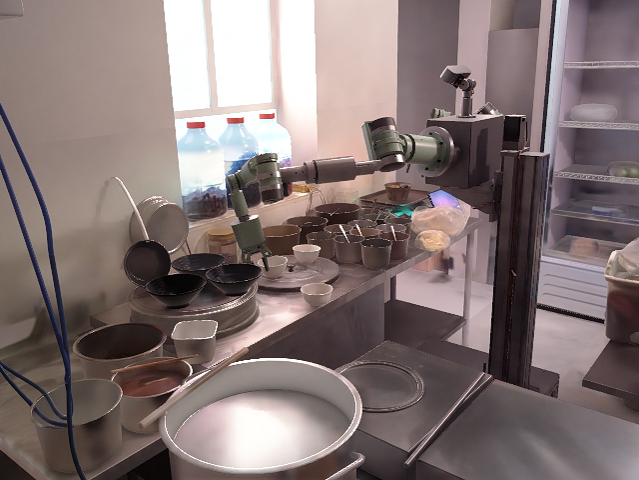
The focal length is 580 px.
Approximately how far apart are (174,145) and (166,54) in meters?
0.323

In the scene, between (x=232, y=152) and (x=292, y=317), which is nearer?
(x=292, y=317)

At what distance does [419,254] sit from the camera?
256.8 cm

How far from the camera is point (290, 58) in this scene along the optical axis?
2.826m

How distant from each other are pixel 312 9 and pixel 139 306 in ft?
5.293

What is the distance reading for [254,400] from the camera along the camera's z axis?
117.9 cm

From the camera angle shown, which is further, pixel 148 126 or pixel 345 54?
pixel 345 54

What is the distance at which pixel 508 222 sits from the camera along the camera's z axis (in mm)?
1980

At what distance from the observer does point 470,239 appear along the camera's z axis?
10.254 ft

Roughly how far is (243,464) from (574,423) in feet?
2.230

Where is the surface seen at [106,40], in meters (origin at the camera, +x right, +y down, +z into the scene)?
(-0.694, -0.648, 1.898)

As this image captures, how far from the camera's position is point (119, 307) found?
207.4 cm

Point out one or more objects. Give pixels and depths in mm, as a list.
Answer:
- white bowl (312, 294): 2083 mm

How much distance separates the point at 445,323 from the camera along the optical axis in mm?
3212

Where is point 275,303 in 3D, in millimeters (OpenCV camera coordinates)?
(-158, 226, 2075)

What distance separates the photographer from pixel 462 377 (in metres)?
1.375

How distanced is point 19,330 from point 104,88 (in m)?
0.819

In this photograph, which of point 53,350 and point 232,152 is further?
point 232,152
